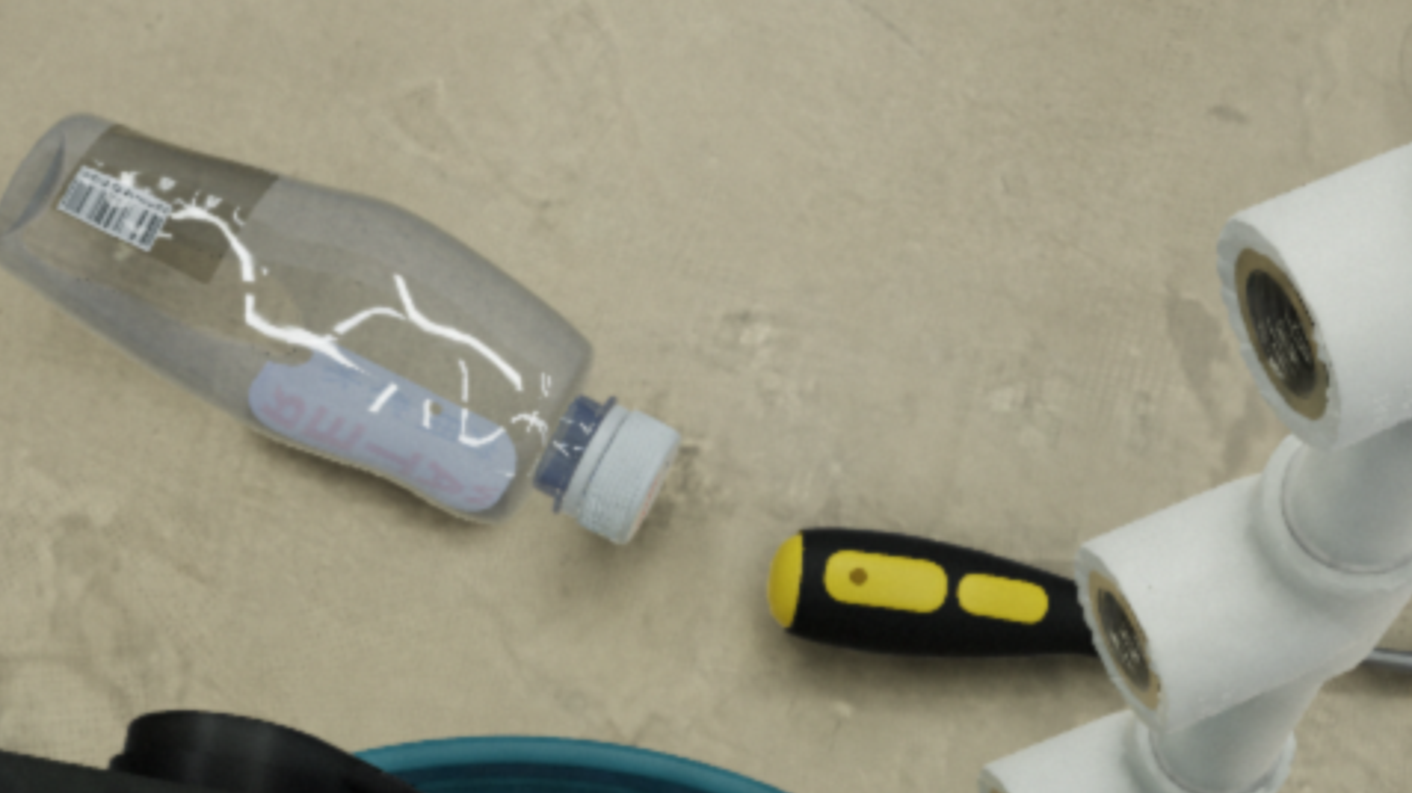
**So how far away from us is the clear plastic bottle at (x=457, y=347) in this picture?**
Approximately 104.4 centimetres

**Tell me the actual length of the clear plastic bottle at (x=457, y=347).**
Approximately 16.3 centimetres

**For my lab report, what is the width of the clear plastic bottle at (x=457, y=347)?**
Approximately 6.5 centimetres

